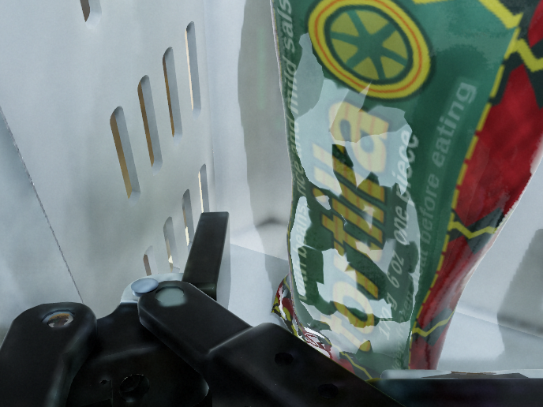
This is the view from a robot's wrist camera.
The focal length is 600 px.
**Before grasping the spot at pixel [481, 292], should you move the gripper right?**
Yes.

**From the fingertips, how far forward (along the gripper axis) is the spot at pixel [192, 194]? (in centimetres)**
2 cm.

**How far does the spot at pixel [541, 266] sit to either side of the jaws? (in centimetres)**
5 cm right.

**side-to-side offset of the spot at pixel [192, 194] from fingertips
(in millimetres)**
56 mm left.

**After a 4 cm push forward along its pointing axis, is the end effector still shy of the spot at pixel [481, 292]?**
No.

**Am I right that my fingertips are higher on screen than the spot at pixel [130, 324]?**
Yes.

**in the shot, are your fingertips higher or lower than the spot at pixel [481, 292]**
Higher.

